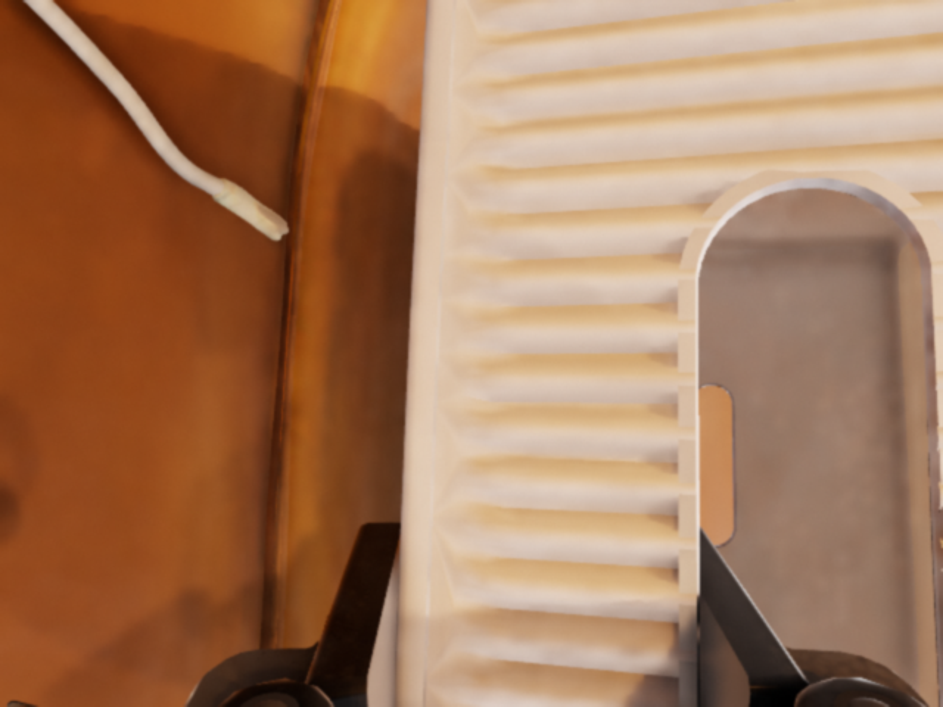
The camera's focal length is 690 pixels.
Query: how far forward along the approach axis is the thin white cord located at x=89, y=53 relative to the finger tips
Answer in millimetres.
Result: 137 mm.
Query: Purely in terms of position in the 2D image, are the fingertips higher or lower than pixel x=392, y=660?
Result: Higher.
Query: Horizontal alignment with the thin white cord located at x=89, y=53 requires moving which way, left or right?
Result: Left.
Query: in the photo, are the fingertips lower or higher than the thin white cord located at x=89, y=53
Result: Lower.
